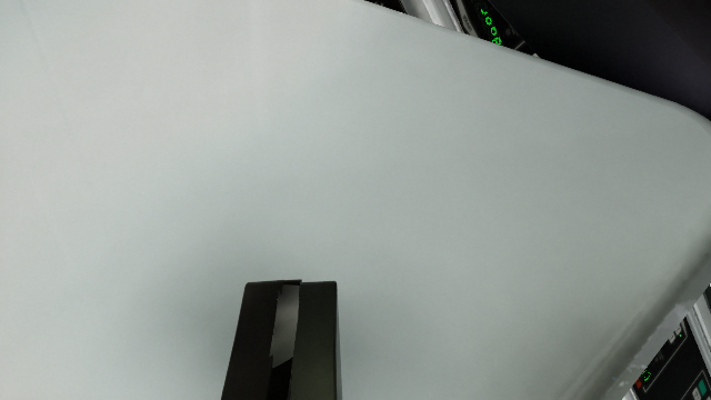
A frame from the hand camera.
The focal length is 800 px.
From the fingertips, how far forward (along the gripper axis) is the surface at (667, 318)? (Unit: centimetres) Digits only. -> 3
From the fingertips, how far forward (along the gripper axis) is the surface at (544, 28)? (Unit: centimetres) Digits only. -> 11
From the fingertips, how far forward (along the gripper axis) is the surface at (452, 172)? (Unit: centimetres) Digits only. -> 7
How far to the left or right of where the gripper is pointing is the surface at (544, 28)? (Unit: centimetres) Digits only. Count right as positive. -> 5
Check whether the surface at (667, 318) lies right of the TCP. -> Yes.
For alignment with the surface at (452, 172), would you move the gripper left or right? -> right
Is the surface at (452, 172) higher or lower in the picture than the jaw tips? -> Higher.
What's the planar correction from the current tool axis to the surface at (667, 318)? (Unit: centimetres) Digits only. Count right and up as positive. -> 6, -2
